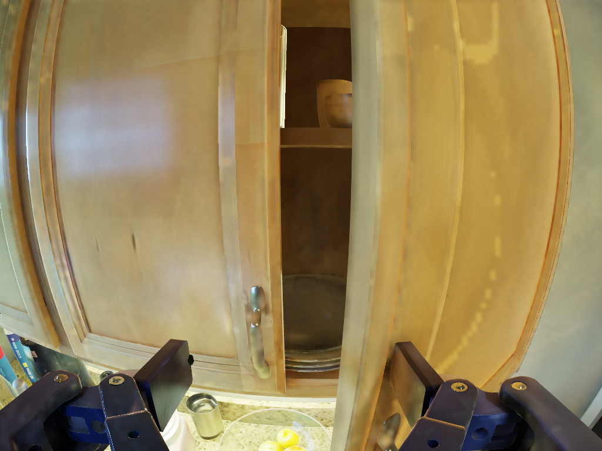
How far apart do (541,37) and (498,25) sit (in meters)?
0.123

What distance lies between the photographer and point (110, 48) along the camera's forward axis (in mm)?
235

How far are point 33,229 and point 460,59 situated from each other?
1.731 feet

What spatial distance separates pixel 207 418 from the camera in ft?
2.131

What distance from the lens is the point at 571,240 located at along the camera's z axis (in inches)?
23.40

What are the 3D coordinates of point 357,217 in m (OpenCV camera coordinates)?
(0.020, -0.003, 0.100)

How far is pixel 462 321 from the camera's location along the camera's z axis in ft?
0.525

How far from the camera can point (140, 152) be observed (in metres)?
0.266

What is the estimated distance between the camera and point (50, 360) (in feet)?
1.493

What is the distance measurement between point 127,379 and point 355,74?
123 mm

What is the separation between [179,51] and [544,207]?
1.294 ft

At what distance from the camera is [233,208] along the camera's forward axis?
270 millimetres

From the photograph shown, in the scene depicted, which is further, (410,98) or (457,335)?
(457,335)

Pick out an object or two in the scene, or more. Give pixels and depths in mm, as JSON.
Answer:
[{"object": "silver metal cup", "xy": [214, 424], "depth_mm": 670}, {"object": "yellow fruit", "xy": [290, 437], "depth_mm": 632}]

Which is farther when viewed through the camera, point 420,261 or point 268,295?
point 268,295

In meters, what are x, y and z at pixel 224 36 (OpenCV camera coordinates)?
(-0.073, -0.180, 0.230)

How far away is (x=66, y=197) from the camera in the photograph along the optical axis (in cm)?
28.1

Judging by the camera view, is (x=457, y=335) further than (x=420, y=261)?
Yes
